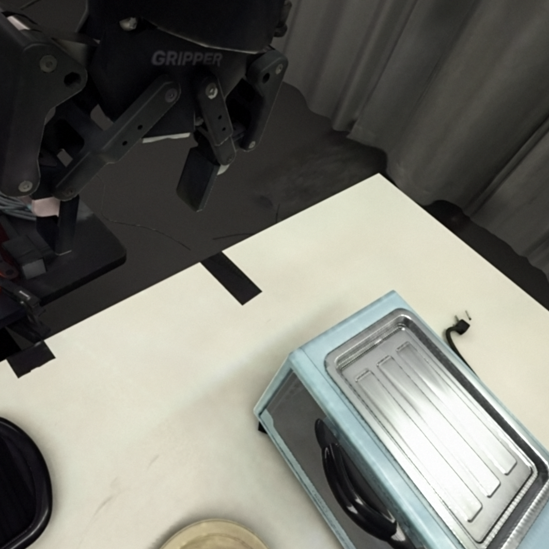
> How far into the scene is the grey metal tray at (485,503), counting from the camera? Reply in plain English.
Estimated at 0.404 metres.
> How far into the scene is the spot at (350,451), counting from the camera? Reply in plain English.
Estimated at 0.409 metres.
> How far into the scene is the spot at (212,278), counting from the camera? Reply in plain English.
Estimated at 0.716 metres.
